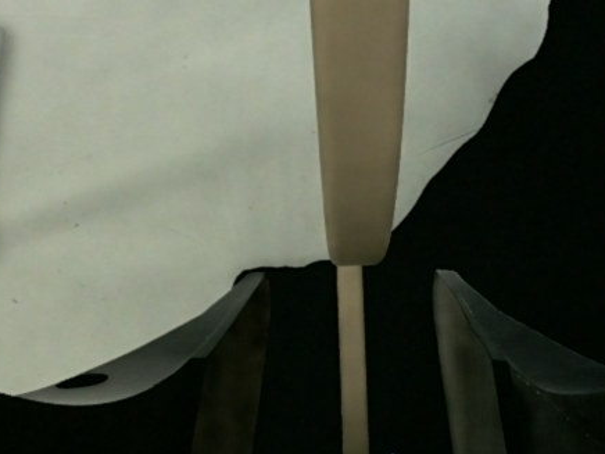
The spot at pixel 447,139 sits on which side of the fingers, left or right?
right

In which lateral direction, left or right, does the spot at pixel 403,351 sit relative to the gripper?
right

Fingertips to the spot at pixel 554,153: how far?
16.9 cm

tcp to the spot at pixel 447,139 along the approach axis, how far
28.8 cm

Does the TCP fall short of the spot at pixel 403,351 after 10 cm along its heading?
no

